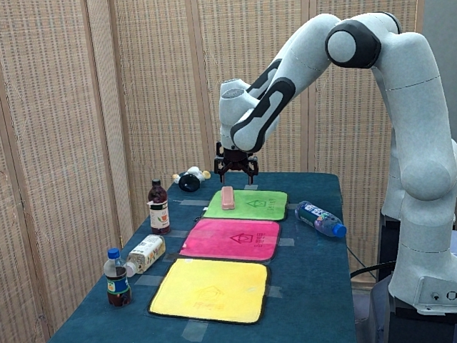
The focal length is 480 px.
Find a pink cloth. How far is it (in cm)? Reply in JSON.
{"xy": [210, 239], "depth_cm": 158.0}
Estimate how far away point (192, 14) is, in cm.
240.4
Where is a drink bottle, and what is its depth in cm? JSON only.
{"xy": [143, 253], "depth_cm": 141.5}
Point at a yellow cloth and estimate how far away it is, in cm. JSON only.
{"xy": [248, 281], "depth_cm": 132.6}
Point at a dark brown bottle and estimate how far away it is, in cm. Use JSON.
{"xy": [159, 216], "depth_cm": 163.3}
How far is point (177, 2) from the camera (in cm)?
241.2
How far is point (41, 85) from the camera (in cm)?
186.6
